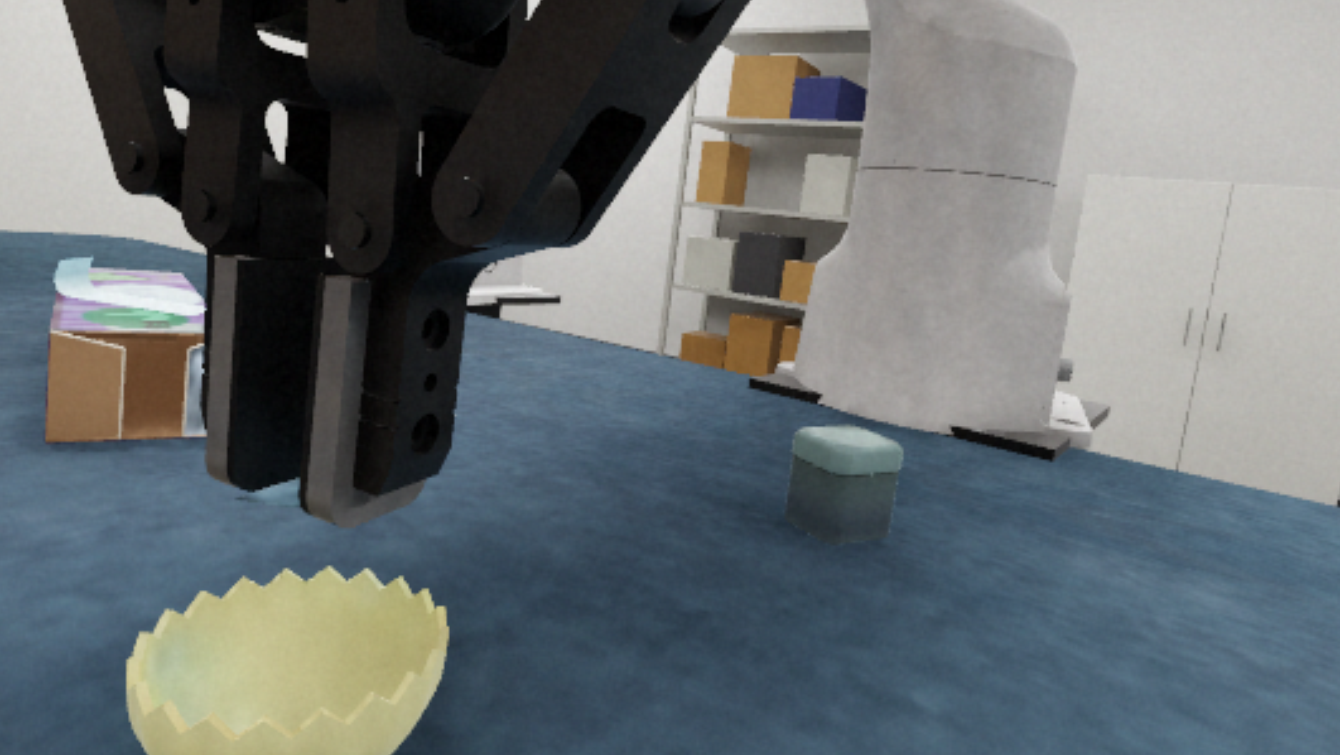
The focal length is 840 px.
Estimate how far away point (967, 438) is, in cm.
44.2
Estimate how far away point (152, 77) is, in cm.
13.8
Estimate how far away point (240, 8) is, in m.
0.120
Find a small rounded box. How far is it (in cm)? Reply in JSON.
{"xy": [851, 498], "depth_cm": 26.7}
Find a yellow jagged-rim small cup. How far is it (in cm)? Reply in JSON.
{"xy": [349, 698], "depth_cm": 15.0}
